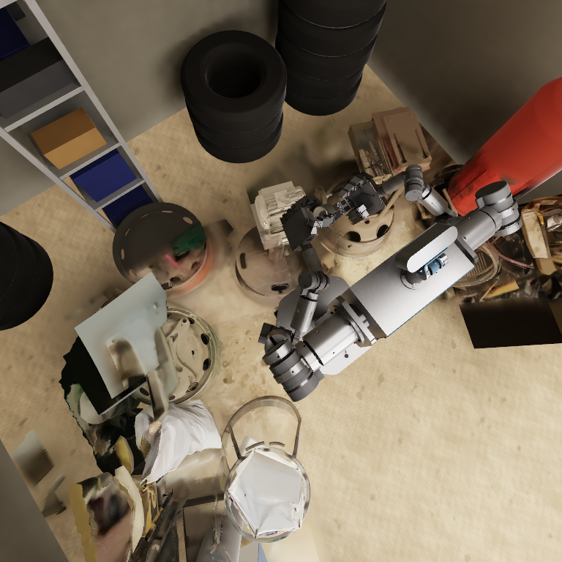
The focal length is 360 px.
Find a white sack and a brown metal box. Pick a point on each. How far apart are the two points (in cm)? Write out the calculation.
White sack: pixel (160, 446), depth ≈ 200.3 cm
Brown metal box: pixel (406, 133), depth ≈ 190.4 cm
Gap across the image ≈ 215.1 cm
Depth gap = 200.3 - 190.4 = 9.9 cm
Distance = √(gap across the image² + depth gap²) = √(215.1² + 9.9²) = 215.3 cm
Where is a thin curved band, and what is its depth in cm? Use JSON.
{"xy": [276, 403], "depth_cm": 263.6}
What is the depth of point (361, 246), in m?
2.748
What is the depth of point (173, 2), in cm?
230.8
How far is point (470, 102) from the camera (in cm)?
267.0
